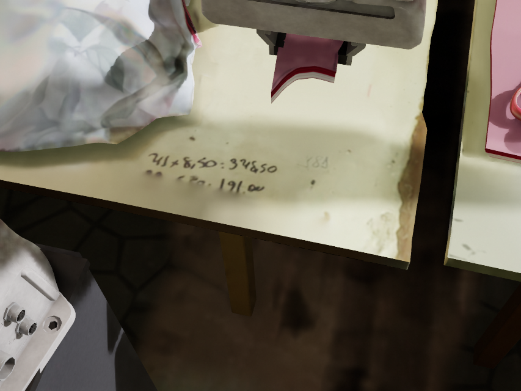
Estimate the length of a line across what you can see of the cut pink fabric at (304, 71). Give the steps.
Real span ≈ 5.9 cm
Endpoints: (274, 67), (335, 76)
Span in pixels = √((335 - 274)² + (76 - 67)²) = 62 px
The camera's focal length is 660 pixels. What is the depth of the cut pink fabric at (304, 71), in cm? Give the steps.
Distance = focal length · real span / span in pixels = 660 · 5.9 / 62 = 62.8 cm
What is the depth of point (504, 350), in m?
1.429
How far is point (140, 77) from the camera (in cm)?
75.5
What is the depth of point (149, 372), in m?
1.500
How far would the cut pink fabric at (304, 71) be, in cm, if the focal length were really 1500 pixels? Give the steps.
Distance = focal length · real span / span in pixels = 1500 · 5.9 / 62 = 142.7 cm
